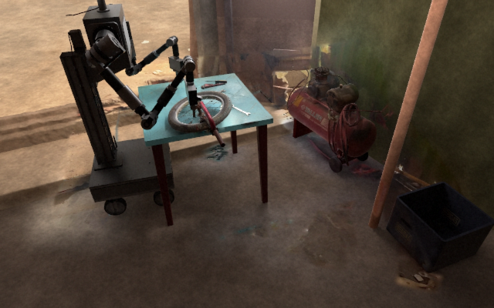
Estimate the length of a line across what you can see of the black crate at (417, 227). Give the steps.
Actual size ≈ 59.6 cm
Edge pixels: (396, 197), (472, 255)
Size in pixels = √((472 − 396)² + (255 − 197)²) = 96 px
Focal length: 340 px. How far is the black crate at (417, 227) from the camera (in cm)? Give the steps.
Depth = focal length × actual size ÷ size in pixels = 340 × 59.6 ÷ 96 = 211.1 cm
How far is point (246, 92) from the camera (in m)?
2.432
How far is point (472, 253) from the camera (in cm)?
215.3
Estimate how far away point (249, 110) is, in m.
2.216
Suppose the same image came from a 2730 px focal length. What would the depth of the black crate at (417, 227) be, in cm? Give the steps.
Depth = focal length × actual size ÷ size in pixels = 2730 × 59.6 ÷ 96 = 1694.9 cm
